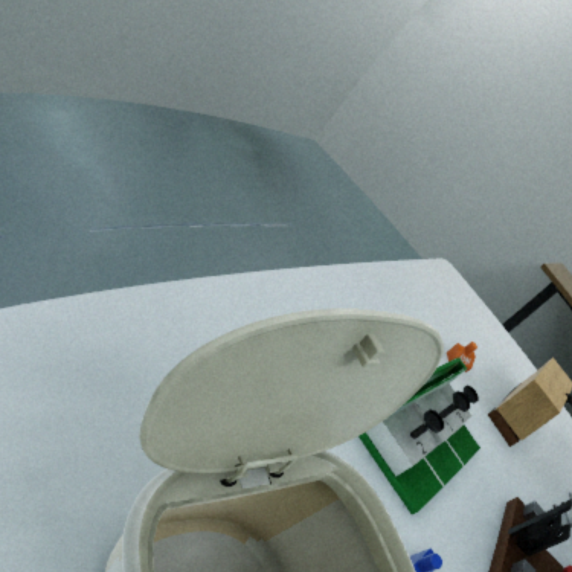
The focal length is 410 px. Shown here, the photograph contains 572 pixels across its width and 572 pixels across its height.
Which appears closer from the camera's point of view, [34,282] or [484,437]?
[484,437]

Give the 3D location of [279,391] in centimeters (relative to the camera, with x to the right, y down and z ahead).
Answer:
(-0.2, 3.3, 12.8)

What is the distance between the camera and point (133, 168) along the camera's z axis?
1.75m

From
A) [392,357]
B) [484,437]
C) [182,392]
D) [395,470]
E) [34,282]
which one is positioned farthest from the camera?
[34,282]

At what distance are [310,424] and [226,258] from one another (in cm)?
152.1

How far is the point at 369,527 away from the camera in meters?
0.18

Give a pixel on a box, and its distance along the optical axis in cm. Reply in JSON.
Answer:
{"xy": [511, 418], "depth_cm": 50.2}

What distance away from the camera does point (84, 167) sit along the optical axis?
1584mm

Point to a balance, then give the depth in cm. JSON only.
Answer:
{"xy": [519, 531], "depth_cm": 34.1}

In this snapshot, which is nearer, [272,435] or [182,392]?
[182,392]

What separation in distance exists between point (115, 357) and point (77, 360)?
0.107 ft

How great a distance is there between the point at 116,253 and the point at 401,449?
1255 millimetres

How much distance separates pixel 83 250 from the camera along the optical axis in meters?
1.28

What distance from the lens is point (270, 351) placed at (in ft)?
0.36

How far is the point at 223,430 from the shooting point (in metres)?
0.13

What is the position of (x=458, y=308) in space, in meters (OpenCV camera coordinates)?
(0.328, 0.039, 0.735)

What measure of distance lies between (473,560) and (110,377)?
15.46 inches

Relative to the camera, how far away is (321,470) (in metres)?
0.19

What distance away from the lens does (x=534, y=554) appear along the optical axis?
340 mm
